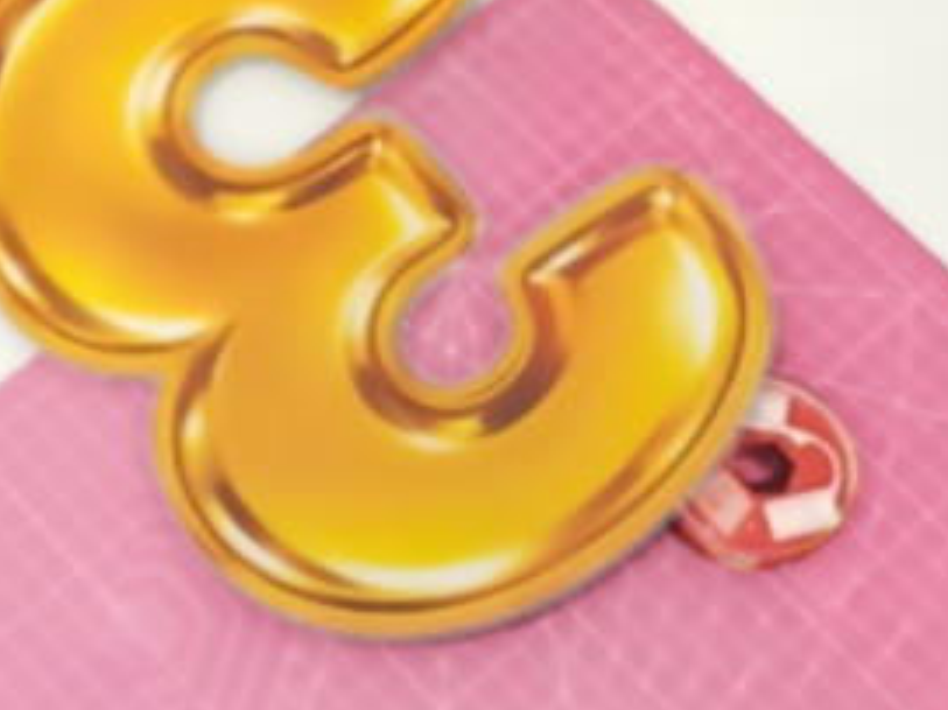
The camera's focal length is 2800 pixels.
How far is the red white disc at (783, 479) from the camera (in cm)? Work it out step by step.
Actual size ≈ 5.7 cm
Edges: (723, 566), (832, 409)
Size in pixels = √((832 − 723)² + (566 − 409)²) = 191 px
Distance from the camera = focal length × actual size ÷ size in pixels = 2800 × 5.7 ÷ 191 = 83.6 cm
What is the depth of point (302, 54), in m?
0.896
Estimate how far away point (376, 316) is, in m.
0.856
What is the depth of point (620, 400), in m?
0.832
